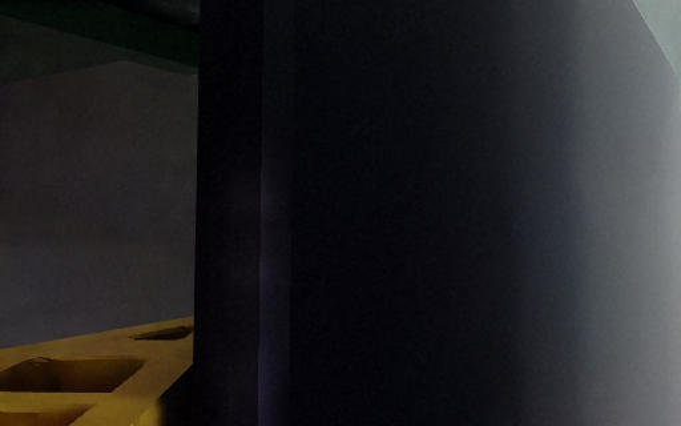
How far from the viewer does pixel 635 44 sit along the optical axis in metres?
0.162

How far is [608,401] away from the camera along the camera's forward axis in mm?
129

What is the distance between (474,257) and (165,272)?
0.937 metres

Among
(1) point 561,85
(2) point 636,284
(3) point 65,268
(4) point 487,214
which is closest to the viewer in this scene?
(4) point 487,214

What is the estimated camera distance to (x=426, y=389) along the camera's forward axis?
0.208 ft

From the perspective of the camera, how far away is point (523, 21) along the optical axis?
0.090m

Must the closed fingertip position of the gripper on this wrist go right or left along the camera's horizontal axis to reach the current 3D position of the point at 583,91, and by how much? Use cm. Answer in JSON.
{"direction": "right", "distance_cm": 2.5}

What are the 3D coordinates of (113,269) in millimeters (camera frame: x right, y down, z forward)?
(-322, 80, 884)

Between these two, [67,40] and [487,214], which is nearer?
[487,214]

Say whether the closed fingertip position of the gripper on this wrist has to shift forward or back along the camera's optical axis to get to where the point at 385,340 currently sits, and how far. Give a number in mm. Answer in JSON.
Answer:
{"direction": "back", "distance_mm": 22}

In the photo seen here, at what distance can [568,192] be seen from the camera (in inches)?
4.25

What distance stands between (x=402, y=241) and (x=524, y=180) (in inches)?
1.44

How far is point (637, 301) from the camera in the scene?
15.8cm

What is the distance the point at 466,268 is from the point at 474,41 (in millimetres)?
27

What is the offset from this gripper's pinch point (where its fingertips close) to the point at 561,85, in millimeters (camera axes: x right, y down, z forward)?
(17, -39, 27)

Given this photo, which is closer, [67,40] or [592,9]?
[592,9]

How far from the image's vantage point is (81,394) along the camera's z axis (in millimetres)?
46

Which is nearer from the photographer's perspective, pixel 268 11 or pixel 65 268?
pixel 268 11

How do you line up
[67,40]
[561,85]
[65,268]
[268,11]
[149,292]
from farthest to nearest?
[149,292] → [65,268] → [67,40] → [561,85] → [268,11]

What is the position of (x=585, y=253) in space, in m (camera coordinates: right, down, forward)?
(0.046, 0.008, 0.117)

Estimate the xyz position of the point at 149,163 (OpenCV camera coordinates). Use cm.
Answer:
(-28.7, -7.5, 93.4)

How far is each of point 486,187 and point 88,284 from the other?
0.860 m

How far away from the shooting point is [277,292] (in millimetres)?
46

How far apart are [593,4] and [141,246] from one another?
87.5 centimetres

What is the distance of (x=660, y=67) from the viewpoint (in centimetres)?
19.7

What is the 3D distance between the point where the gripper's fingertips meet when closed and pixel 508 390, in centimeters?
0.7
